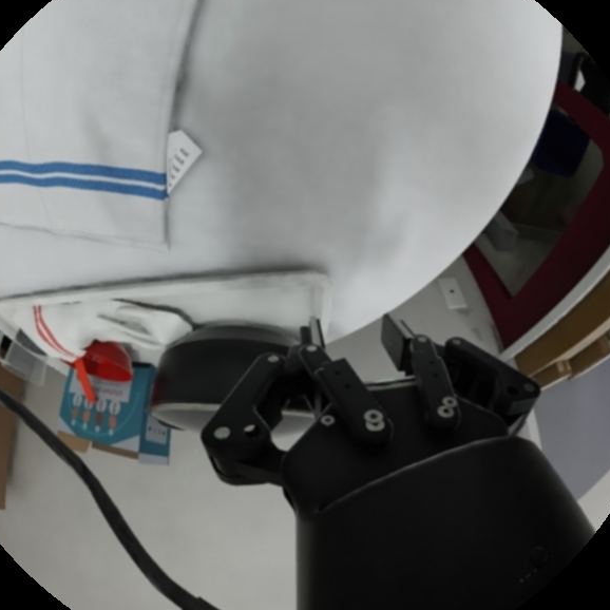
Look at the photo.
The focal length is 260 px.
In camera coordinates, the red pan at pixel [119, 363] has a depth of 32.2 cm.
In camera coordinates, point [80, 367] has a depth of 32.1 cm.
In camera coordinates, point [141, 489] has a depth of 45.3 cm.
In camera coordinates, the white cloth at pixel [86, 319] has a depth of 25.2 cm.
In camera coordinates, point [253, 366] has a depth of 11.4 cm.
